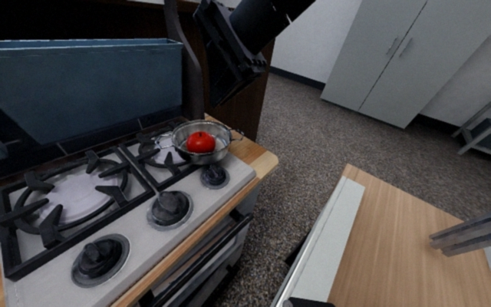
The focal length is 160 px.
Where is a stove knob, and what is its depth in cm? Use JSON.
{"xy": [103, 252], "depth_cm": 16.3}
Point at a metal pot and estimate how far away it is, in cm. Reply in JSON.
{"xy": [223, 139], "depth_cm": 31.3}
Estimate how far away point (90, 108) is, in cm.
24.6
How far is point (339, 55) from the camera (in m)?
1.694
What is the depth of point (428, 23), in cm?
125.0
